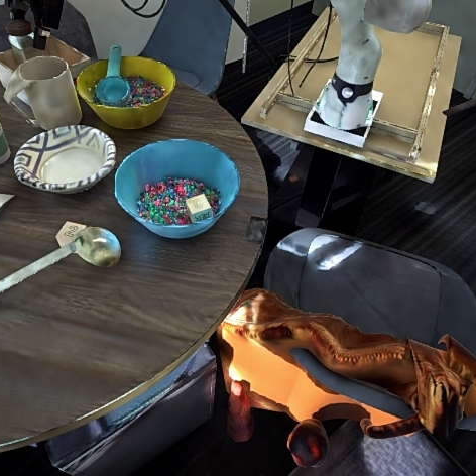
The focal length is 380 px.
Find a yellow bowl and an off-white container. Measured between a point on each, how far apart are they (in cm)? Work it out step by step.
Yellow bowl: pixel (115, 115), depth ≈ 65.4 cm
Off-white container: pixel (44, 89), depth ≈ 61.9 cm
Offset across the image ≈ 10.9 cm
Depth offset = 65.4 - 61.9 = 3.5 cm
Distance = sqrt(offset across the image^2 + depth offset^2) = sqrt(10.9^2 + 3.5^2) = 11.4 cm
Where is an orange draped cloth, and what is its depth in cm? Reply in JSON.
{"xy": [269, 338], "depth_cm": 80.0}
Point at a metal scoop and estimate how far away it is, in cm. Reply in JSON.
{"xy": [92, 245], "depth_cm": 47.7}
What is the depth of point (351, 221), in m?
1.70
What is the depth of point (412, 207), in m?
2.06
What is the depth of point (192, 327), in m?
0.47
